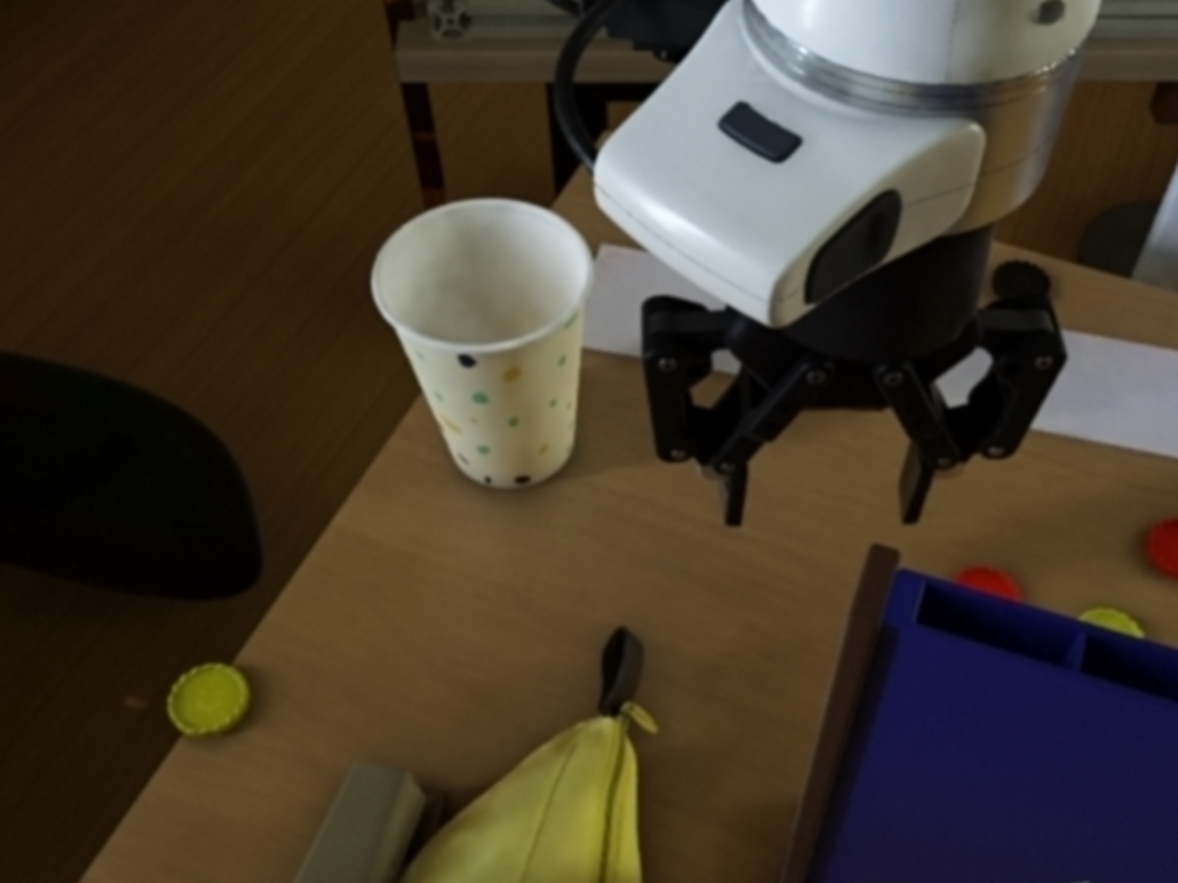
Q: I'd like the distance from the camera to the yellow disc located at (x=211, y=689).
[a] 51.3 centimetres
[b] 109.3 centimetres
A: a
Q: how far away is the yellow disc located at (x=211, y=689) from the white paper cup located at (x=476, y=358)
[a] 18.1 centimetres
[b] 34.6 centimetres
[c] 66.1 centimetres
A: a
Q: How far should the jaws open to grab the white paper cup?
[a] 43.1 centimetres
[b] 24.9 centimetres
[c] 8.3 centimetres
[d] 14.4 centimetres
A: c
